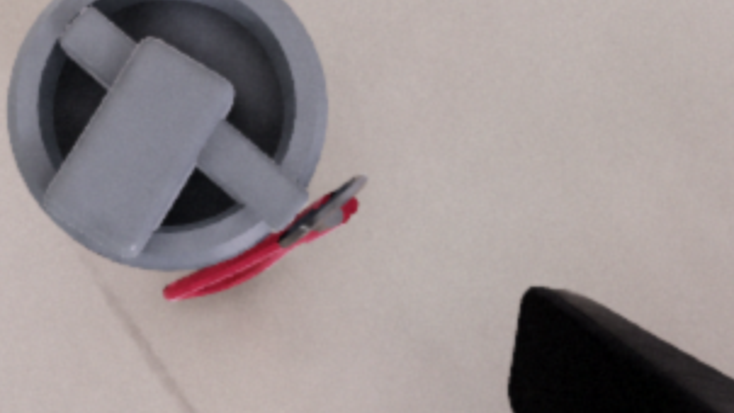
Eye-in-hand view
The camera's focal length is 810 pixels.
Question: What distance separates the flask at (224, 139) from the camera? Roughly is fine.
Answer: about 18 centimetres

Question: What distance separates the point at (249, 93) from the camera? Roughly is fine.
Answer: about 20 centimetres

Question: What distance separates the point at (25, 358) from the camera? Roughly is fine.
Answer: about 31 centimetres

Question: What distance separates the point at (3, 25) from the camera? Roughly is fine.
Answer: about 31 centimetres

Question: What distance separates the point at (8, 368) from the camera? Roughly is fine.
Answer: about 30 centimetres

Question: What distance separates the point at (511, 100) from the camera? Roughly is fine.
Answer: about 35 centimetres

